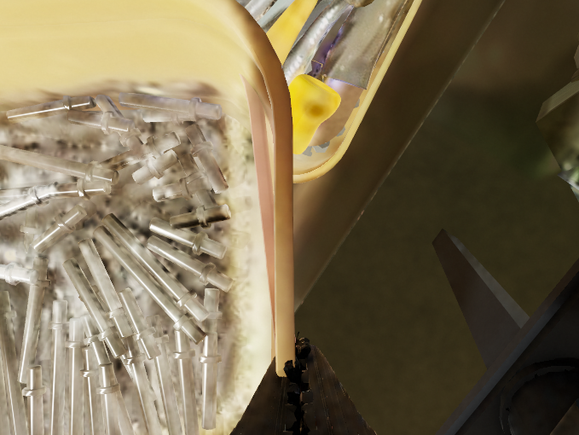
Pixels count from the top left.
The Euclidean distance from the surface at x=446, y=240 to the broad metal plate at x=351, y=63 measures 68.0 cm.
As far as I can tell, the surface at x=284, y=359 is 7.8 cm from the camera.
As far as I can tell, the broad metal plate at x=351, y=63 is 24.8 cm from the camera.
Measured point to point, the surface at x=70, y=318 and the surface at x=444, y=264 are 66.7 cm apart.
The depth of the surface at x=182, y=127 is 14.1 cm.
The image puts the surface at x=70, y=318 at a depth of 15.0 cm.
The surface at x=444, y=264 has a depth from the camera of 72.1 cm.
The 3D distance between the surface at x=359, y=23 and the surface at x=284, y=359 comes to 22.0 cm.
